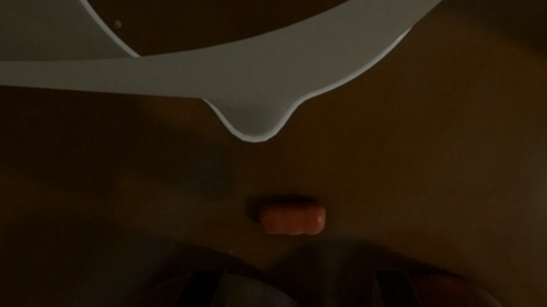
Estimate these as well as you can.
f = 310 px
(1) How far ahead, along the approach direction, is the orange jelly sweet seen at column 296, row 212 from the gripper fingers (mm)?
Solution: 36
